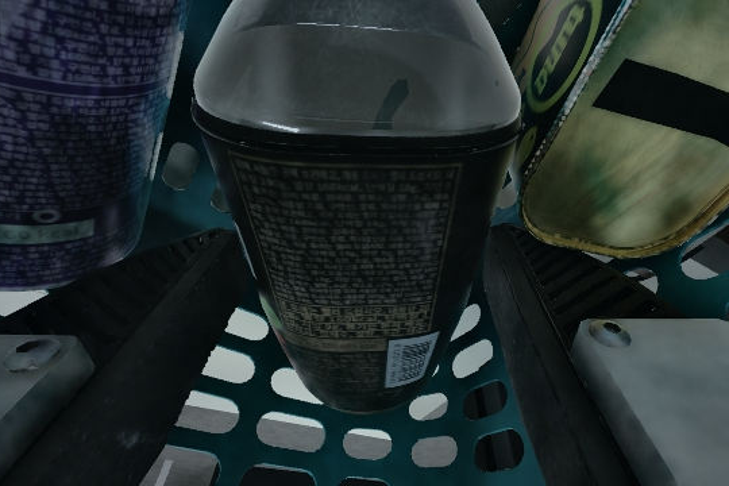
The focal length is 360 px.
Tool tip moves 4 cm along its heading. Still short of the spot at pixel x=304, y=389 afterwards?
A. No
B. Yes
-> B
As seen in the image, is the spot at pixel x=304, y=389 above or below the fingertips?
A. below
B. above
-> A
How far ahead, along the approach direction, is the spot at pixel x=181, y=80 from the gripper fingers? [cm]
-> 1.7 cm
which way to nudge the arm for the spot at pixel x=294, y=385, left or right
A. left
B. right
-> A
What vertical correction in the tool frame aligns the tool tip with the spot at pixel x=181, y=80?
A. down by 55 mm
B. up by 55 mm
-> B
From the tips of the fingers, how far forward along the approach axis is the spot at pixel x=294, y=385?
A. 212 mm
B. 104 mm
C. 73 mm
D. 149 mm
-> C
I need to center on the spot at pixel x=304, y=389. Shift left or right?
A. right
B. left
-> B
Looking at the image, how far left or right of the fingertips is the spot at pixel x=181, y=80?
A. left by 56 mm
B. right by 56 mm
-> A
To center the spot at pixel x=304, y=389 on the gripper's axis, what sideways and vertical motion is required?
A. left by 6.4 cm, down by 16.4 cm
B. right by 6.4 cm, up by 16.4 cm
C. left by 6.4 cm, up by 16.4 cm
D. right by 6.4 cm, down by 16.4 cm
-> A
